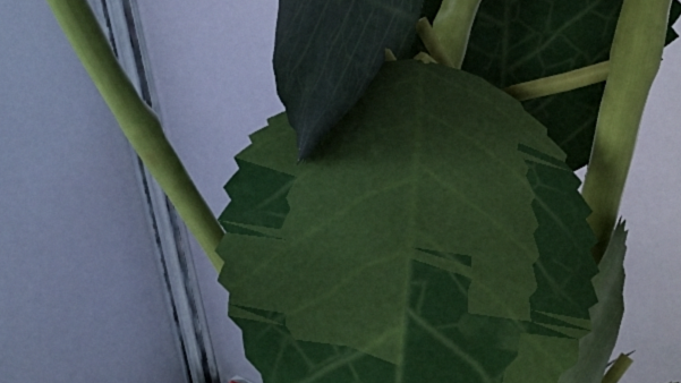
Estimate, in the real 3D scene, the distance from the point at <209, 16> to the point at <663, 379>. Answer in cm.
45.1
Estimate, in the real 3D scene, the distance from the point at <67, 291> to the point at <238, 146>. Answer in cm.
23.2
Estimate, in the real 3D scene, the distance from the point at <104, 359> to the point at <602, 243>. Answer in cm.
85.8
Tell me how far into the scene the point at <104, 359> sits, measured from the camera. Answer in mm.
889
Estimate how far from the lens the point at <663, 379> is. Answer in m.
0.571
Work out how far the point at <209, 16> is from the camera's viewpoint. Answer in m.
0.725
